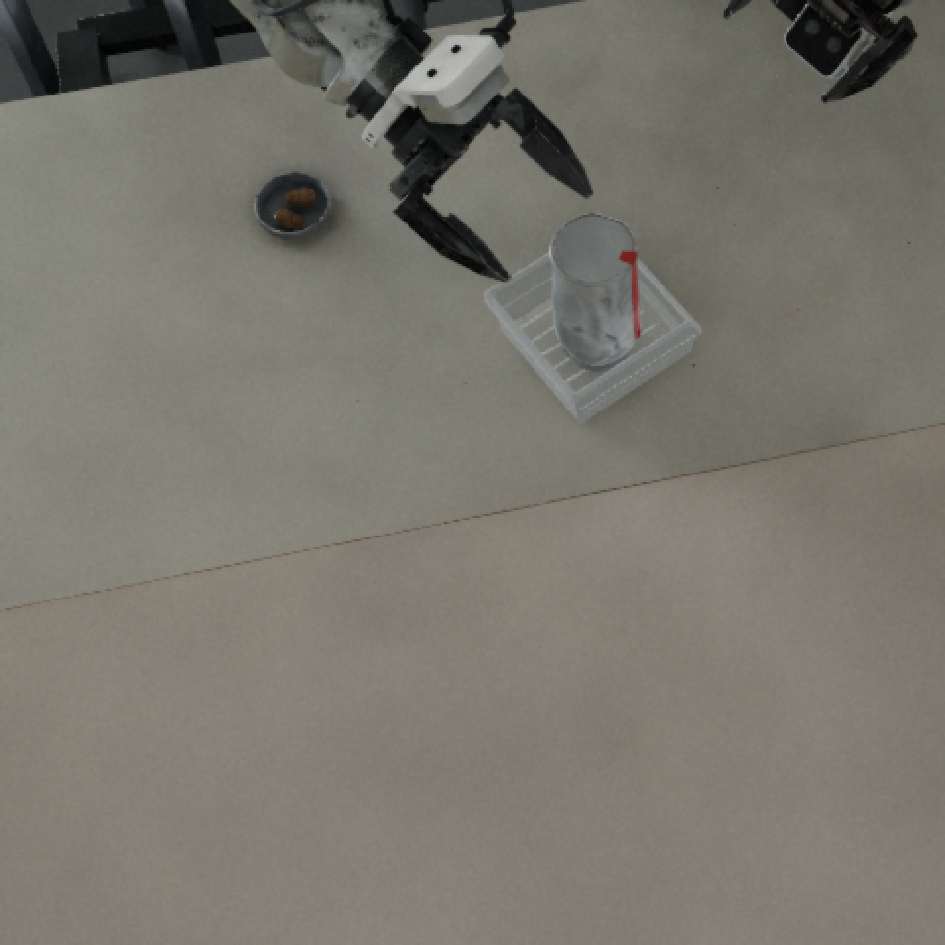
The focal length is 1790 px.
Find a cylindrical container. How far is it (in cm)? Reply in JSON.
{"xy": [613, 300], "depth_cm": 106.4}
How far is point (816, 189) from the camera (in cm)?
120.5
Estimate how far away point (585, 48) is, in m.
1.267
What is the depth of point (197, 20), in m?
2.057
